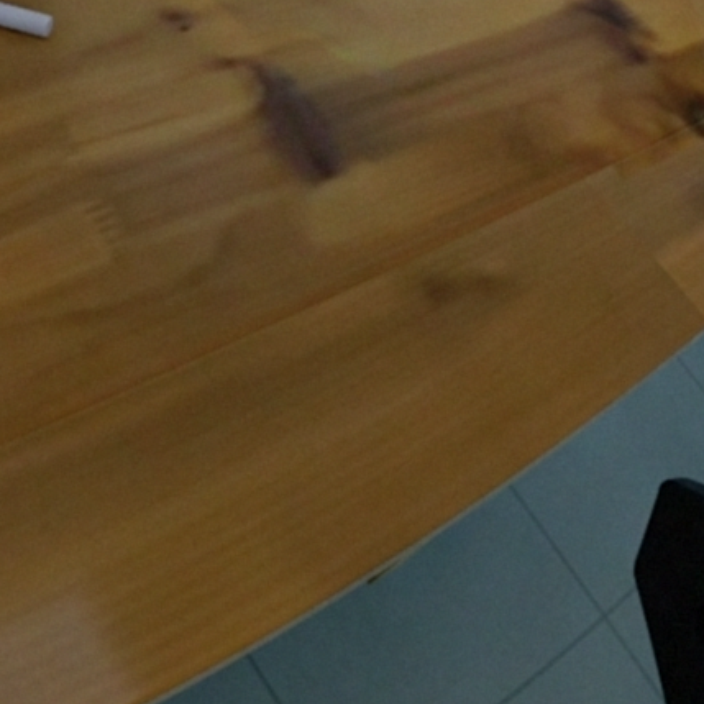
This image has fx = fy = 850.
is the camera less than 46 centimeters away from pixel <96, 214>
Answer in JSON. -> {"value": true}
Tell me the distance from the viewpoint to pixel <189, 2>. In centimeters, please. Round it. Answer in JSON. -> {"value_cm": 29}
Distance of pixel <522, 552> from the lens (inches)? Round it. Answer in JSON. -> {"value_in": 41}
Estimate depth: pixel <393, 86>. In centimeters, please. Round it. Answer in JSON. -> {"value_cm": 29}
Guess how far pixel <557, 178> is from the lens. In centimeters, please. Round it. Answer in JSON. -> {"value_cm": 29}
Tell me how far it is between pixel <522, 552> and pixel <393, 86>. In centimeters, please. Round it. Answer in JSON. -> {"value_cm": 84}
